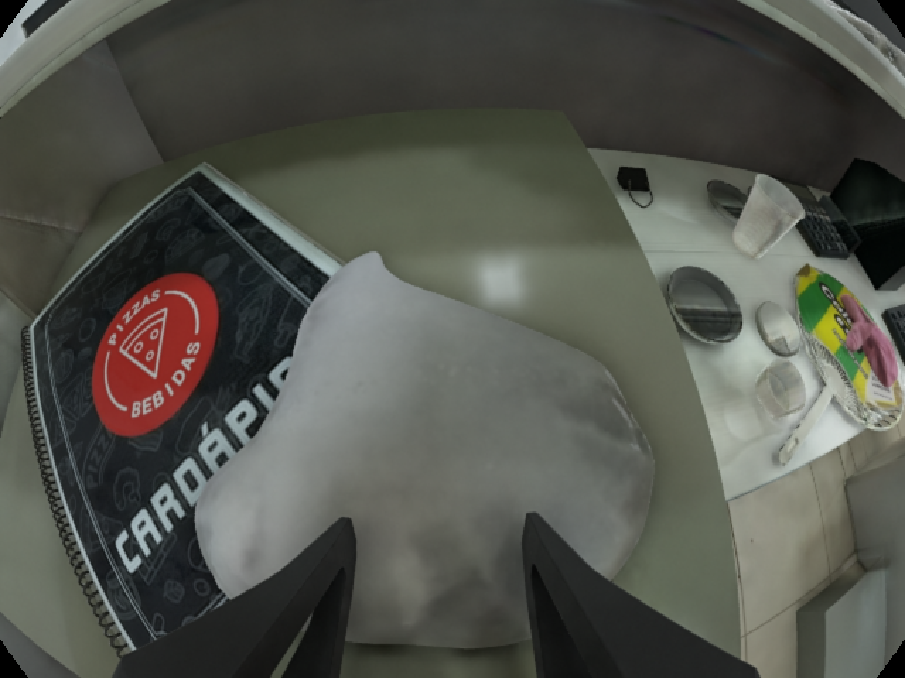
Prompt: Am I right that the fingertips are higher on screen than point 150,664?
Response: yes

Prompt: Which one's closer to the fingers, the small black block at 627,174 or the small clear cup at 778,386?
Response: the small clear cup

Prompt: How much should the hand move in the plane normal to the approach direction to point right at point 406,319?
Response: 0.5 inches left and 1.8 inches up

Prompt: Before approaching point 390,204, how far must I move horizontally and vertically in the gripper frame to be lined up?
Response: 1.3 inches left and 3.6 inches up

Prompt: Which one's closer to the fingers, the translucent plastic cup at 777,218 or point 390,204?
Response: point 390,204

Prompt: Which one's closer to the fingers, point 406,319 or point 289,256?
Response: point 406,319

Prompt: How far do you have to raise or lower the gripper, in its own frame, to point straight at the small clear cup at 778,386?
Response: 1.8 inches down

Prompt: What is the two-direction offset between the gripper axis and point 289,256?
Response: 3.3 inches left and 2.6 inches up

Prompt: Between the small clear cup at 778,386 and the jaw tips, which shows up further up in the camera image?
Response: the small clear cup at 778,386

